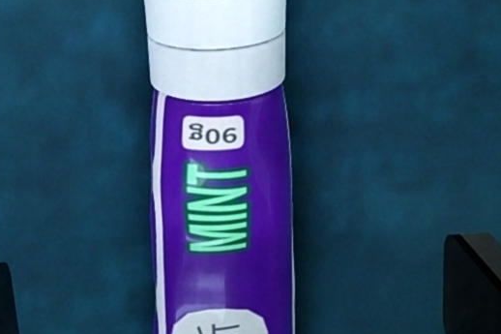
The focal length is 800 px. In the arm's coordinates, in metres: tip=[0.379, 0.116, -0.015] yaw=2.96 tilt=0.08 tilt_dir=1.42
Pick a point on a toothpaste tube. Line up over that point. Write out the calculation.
Toothpaste tube: at (199, 62)
Going straight down, the gripper lands at: (217, 201)
Error right in the picture ≈ -0.002 m
Error up in the picture ≈ 0.035 m
Picture right, in the arm's axes = (cos(yaw), sin(yaw)) = (cos(2.96), sin(2.96)) = (-0.984, 0.181)
Picture up, in the arm's axes = (-sin(yaw), cos(yaw)) = (-0.181, -0.984)
Move = error right × picture right + error up × picture up = -0.002 × (-0.984, 0.181) + 0.035 × (-0.181, -0.984) = (-0.004, -0.035) m
New position = tip + move = (0.379, 0.116) + (-0.004, -0.035) = (0.375, 0.081) m
Length of the move = √((-0.004)² + (-0.035)²) = 0.035 m
Lined up already (within 0.02 m)? 0.035 ≥ 0.02, so no
